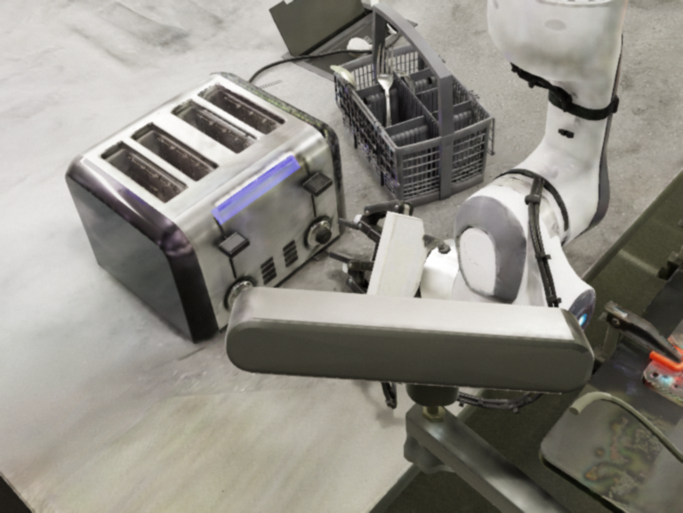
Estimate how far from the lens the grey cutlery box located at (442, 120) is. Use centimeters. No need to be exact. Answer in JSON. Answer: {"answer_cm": 107}
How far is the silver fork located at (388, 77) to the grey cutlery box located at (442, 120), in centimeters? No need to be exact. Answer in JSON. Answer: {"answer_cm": 17}
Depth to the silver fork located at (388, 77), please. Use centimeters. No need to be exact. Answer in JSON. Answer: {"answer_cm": 119}
